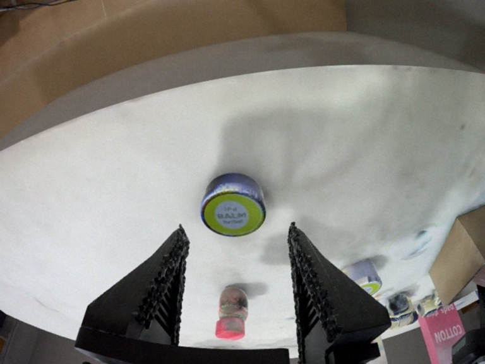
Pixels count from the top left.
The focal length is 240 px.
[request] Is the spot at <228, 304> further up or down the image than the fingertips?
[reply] In the image, the spot at <228, 304> appears further down.
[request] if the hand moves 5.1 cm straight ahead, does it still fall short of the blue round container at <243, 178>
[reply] No
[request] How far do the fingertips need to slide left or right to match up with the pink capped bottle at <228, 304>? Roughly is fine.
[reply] About 1 cm left.
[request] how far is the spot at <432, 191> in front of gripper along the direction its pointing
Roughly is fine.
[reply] 3 cm from the fingertips.
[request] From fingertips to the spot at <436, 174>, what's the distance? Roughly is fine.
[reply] 16 cm.
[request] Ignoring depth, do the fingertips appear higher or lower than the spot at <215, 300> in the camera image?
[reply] In the camera image, the fingertips appear higher than the spot at <215, 300>.
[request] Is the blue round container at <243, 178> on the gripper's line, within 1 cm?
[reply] No
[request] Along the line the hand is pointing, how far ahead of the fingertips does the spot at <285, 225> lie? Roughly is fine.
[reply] 3 cm or so.
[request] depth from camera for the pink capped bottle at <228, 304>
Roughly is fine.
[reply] Close to 21 cm.
